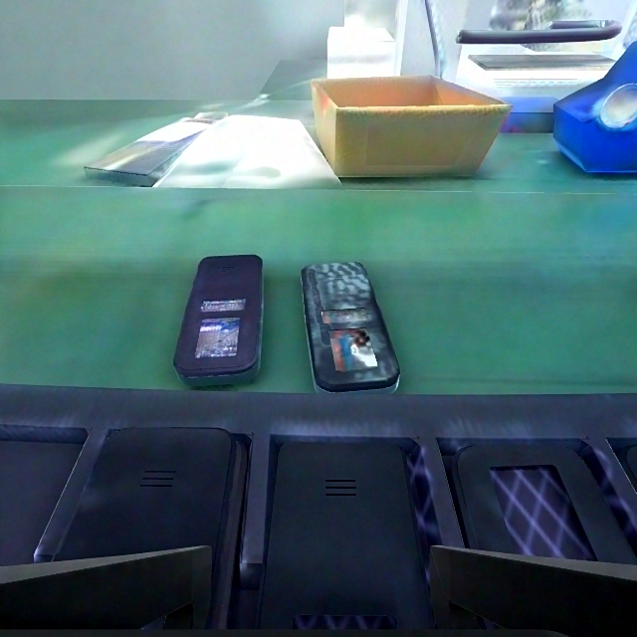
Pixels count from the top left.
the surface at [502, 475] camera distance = 14 centimetres
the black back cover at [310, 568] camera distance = 12 centimetres
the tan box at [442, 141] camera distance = 46 centimetres
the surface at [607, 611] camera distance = 4 centimetres
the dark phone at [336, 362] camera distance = 22 centimetres
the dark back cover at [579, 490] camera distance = 13 centimetres
